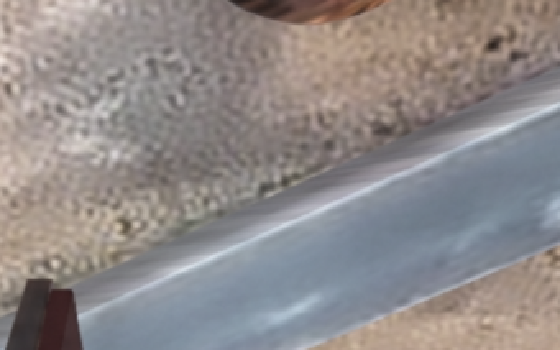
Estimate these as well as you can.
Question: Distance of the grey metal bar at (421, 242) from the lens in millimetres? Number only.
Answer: 238

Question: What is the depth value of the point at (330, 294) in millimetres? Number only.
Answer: 242

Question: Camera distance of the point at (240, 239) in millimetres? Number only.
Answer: 240

